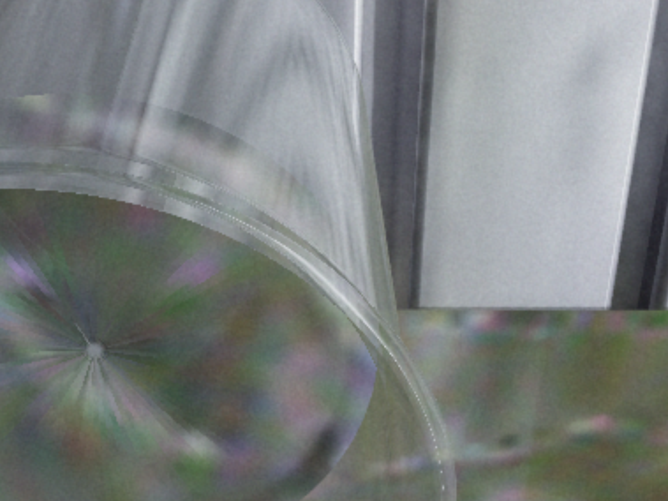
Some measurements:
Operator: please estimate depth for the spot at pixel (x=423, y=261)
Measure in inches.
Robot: 7.2 inches
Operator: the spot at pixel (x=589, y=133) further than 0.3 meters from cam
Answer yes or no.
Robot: no
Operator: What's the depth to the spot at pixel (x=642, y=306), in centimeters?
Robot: 20.4 centimeters
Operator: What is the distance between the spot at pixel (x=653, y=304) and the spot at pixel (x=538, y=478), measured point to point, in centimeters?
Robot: 3.8 centimeters
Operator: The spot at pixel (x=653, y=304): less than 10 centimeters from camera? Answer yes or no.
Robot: no
